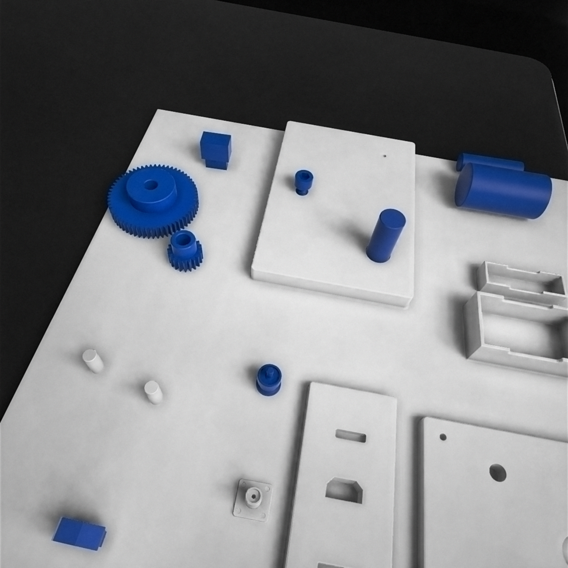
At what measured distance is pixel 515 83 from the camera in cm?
46.0

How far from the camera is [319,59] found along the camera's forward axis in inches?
17.92

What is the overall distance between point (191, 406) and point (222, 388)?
20 mm

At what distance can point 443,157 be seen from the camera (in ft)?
1.285

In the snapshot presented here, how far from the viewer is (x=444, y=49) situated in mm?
483

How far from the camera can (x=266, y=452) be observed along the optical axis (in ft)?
0.802

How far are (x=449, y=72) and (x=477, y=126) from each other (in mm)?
83

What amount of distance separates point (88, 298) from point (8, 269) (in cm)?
6.4

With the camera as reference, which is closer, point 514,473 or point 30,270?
point 514,473

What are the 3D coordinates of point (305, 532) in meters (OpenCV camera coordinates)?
(0.010, 0.120, 0.219)

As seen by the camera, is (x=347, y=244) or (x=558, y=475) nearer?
(x=558, y=475)

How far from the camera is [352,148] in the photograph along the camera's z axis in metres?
0.358

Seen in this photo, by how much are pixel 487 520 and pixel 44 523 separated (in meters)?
0.218

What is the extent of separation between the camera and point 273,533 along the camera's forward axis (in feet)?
0.736

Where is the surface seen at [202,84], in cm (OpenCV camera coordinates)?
(-7.6, -18.5, 41.9)

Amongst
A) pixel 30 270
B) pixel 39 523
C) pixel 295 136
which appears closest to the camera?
pixel 39 523

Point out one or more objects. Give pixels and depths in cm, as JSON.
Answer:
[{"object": "small blue stepped cylinder", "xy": [270, 371], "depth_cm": 24.6}, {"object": "small blue gear", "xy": [189, 255], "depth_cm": 29.3}, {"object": "thick blue cylinder", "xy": [485, 189], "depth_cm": 32.6}, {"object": "blue peg", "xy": [376, 246], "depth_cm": 29.0}]

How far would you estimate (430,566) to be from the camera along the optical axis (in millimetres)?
215
